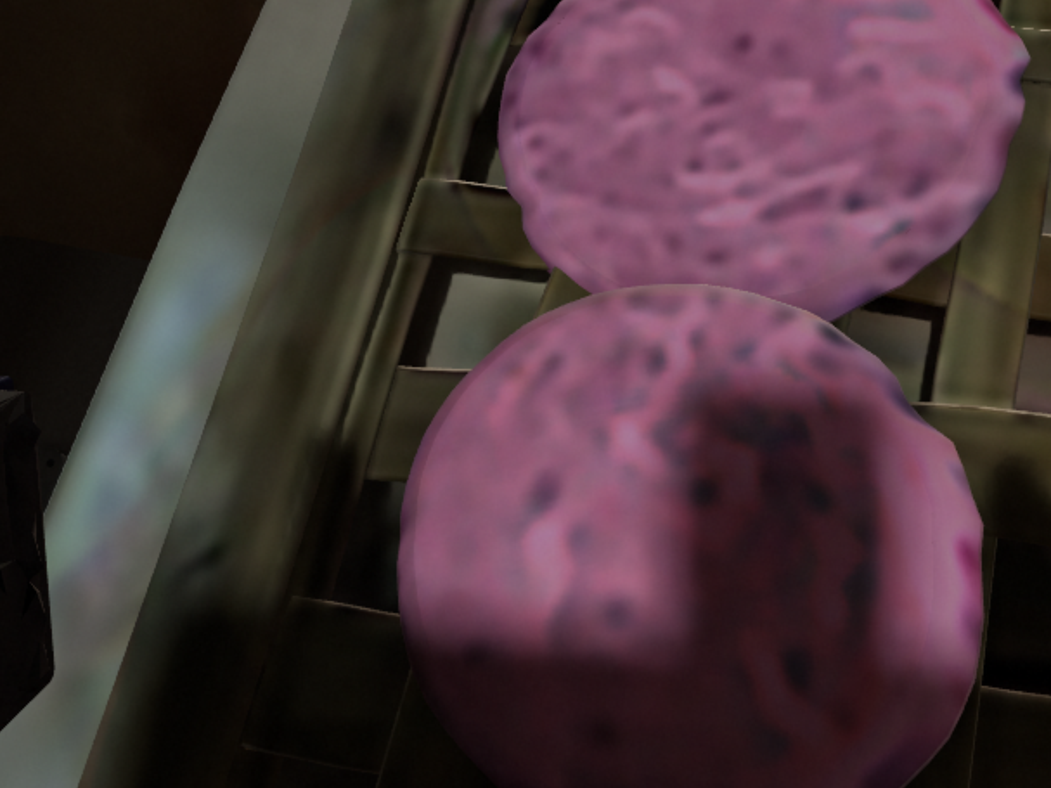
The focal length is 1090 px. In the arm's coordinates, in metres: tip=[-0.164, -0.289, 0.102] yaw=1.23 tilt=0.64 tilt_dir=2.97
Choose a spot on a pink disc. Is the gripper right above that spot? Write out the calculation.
Pink disc: at (677, 70)
Spot straight below the gripper: (629, 675)
Error right in the image ≈ 0.004 m
Error up in the image ≈ 0.098 m
Image right, in the arm's axes = (cos(yaw), sin(yaw)) = (cos(1.23), sin(1.23)) = (0.334, 0.942)
Image up, in the arm's axes = (-sin(yaw), cos(yaw)) = (-0.942, 0.334)
Move = error right × image right + error up × image up = 0.004 × (0.334, 0.942) + 0.098 × (-0.942, 0.334) = (-0.091, 0.037) m
Goal = tip + move = (-0.164, -0.289) + (-0.091, 0.037) = (-0.255, -0.252) m
Length of the move = √((-0.091)² + 0.037²) = 0.098 m
Lined up (within 0.02 m)? 0.098 ≥ 0.02, so no
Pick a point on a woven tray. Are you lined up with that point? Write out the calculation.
Woven tray: at (352, 267)
Spot straight below the gripper: (629, 675)
Error right in the image ≈ -0.046 m
Error up in the image ≈ 0.062 m
Image right, in the arm's axes = (cos(yaw), sin(yaw)) = (cos(1.23), sin(1.23)) = (0.334, 0.942)
Image up, in the arm's axes = (-sin(yaw), cos(yaw)) = (-0.942, 0.334)
Move = error right × image right + error up × image up = -0.046 × (0.334, 0.942) + 0.062 × (-0.942, 0.334) = (-0.074, -0.023) m
Goal = tip + move = (-0.164, -0.289) + (-0.074, -0.023) = (-0.238, -0.312) m
Length of the move = √((-0.074)² + (-0.023)²) = 0.077 m
Lined up (within 0.02 m)? 0.077 ≥ 0.02, so no
